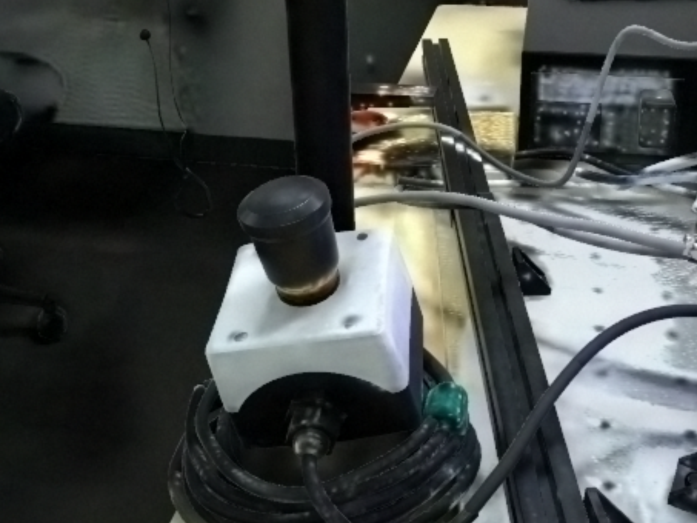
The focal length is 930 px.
Now determine: pixel (508,306) or pixel (305,23), which is farther from the camera?
=> Pixel (508,306).
Estimate how far pixel (682,262) lies from the emergency stop button box near (285,313) in the physical scene. No need to be exact. Spell it out.
=> Twelve inches.
Which is closest to the camera between pixel (682,262) and pixel (485,396)?
=> Pixel (485,396).
Not the pixel distance, the real one: how far is pixel (508,306) from pixel (670,82)? No need to be exact. Spell it out.
=> Eleven inches.
Distance from camera to the emergency stop button box near (285,313): does it exceed 7 inches?
=> Yes.
Distance of pixel (433,23) from camera < 97 inches?
=> Yes.
